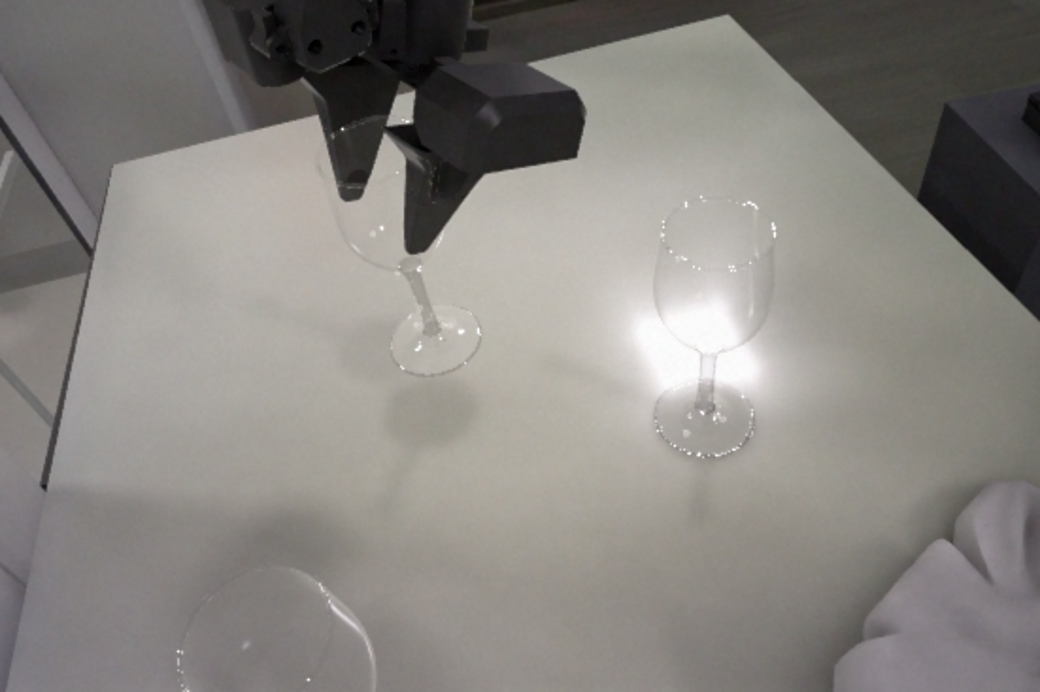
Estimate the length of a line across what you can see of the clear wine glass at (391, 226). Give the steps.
Physical span ≈ 15.1 cm
Opposite edges: (356, 120), (440, 374)
Span in the image = √((440 - 356)² + (374 - 120)²) = 268 px
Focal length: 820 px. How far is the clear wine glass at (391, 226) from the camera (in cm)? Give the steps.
Depth = focal length · physical span / span in the image = 820 · 15.1 / 268 = 46.2 cm
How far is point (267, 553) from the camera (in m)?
0.435
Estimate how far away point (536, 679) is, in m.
0.374
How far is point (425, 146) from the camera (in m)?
0.316
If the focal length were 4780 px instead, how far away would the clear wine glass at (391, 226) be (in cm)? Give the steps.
Depth = focal length · physical span / span in the image = 4780 · 15.1 / 268 = 269.3 cm
